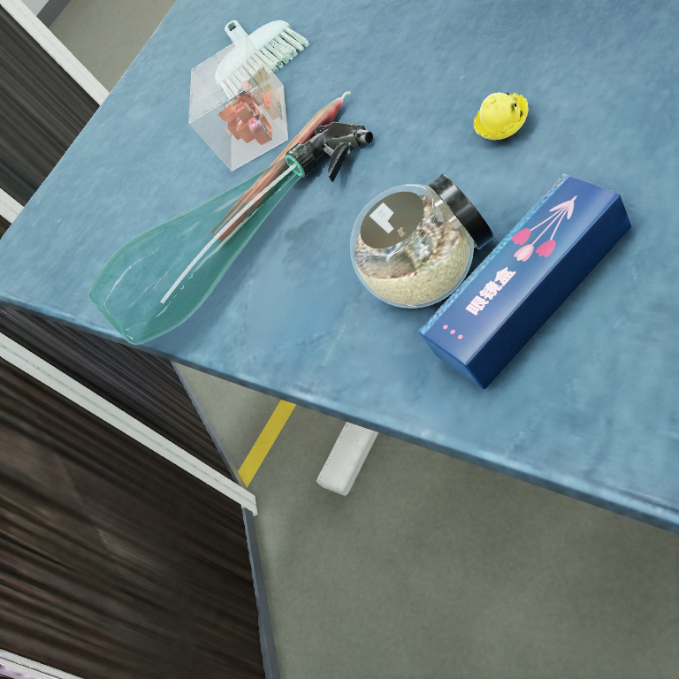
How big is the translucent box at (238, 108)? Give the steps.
Actual size: about 13.3 cm
Edge pixels: (207, 59), (266, 152)
Apparent size = sqrt((266 - 207)^2 + (152 - 59)^2) = 110 px
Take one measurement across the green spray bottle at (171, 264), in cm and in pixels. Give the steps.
Actual size: about 22.7 cm
Edge pixels: (112, 324), (273, 163)
Apparent size = sqrt((273 - 112)^2 + (324 - 163)^2) = 228 px
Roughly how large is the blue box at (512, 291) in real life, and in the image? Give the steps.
Actual size: about 16.5 cm
Edge pixels: (448, 364), (606, 188)
Apparent size = sqrt((606 - 448)^2 + (364 - 188)^2) = 237 px
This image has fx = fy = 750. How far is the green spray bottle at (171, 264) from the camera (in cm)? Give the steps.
Depth = focal length * actual size / apparent size = 750 * 22.7 / 228 = 74.7 cm
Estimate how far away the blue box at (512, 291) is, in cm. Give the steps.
Depth = focal length * actual size / apparent size = 750 * 16.5 / 237 = 52.2 cm
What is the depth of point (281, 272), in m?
0.724
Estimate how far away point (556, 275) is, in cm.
52.0
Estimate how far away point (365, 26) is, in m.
0.887
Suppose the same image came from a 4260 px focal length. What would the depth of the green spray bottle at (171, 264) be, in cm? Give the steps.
Depth = focal length * actual size / apparent size = 4260 * 22.7 / 228 = 424.1 cm
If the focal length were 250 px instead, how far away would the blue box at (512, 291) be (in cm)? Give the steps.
Depth = focal length * actual size / apparent size = 250 * 16.5 / 237 = 17.4 cm
